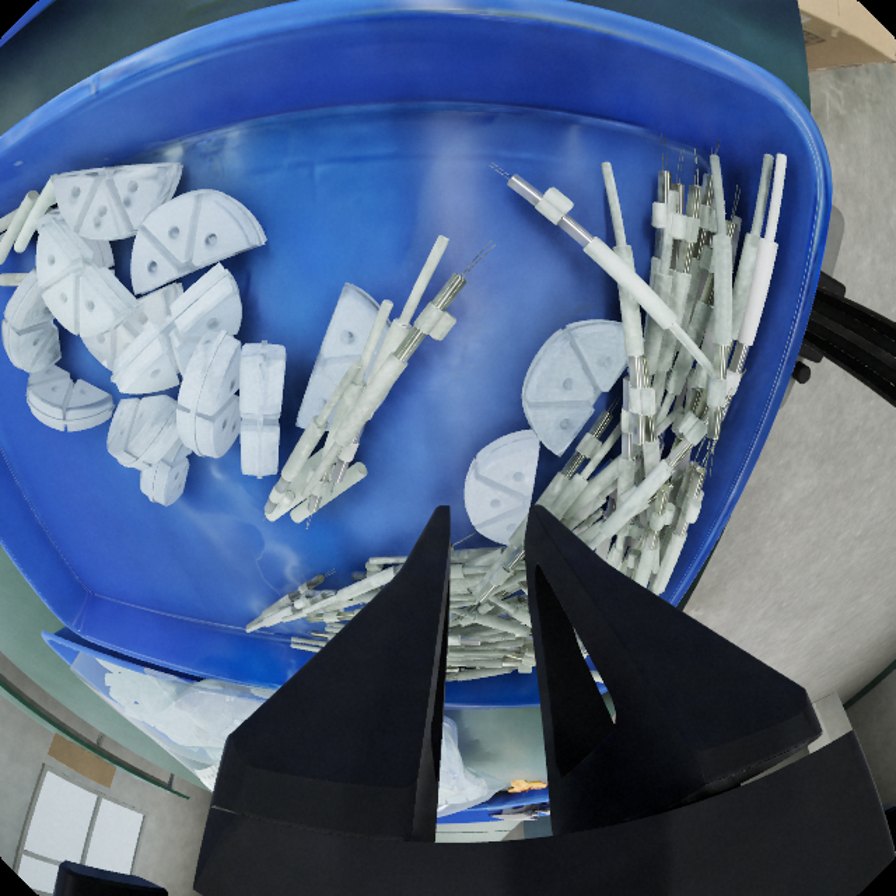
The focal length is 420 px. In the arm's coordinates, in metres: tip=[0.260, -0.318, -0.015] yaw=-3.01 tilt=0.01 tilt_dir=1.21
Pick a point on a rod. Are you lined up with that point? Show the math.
Rod: at (640, 399)
Spot straight below the gripper: (483, 472)
Error right in the picture ≈ 0.037 m
Error up in the picture ≈ 0.031 m
Picture right, in the arm's axes = (cos(yaw), sin(yaw)) = (cos(-3.01), sin(-3.01)) = (-0.991, -0.131)
Picture up, in the arm's axes = (-sin(yaw), cos(yaw)) = (0.131, -0.991)
Move = error right × picture right + error up × picture up = 0.037 × (-0.991, -0.131) + 0.031 × (0.131, -0.991) = (-0.033, -0.036) m
Target = tip + move = (0.260, -0.318) + (-0.033, -0.036) = (0.227, -0.354) m
Length of the move = √((-0.033)² + (-0.036)²) = 0.049 m
Lined up (within 0.02 m)? 0.049 ≥ 0.02, so no
